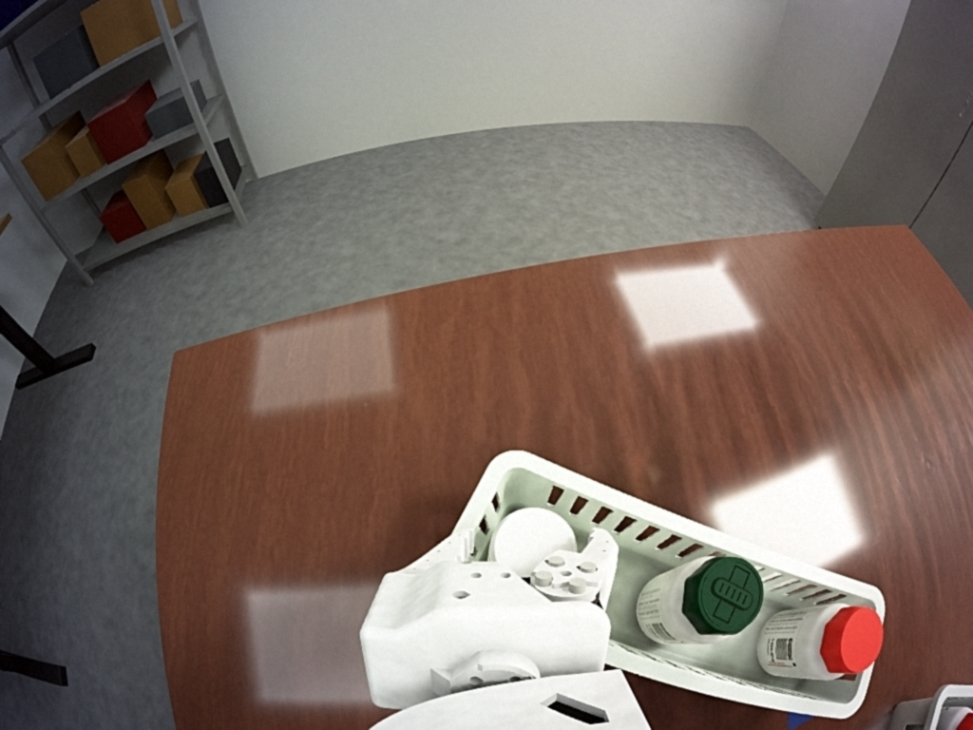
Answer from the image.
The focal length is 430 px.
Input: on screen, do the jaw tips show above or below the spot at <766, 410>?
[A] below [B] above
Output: [A]
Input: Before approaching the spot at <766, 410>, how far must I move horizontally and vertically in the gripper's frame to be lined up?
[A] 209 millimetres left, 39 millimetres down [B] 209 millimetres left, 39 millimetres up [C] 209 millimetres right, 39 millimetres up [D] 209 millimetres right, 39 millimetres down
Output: [C]
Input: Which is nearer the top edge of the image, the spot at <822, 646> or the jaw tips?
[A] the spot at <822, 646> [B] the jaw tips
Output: [B]
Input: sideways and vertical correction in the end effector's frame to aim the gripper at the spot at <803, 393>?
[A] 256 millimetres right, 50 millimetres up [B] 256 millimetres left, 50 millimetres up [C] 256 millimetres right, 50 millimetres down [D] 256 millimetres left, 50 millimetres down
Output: [A]
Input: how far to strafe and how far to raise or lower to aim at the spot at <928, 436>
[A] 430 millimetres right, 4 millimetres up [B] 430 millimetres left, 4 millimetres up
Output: [A]
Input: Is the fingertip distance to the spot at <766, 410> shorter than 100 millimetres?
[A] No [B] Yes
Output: [A]
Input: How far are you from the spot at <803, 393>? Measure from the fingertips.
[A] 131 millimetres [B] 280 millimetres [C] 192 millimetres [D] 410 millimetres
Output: [B]
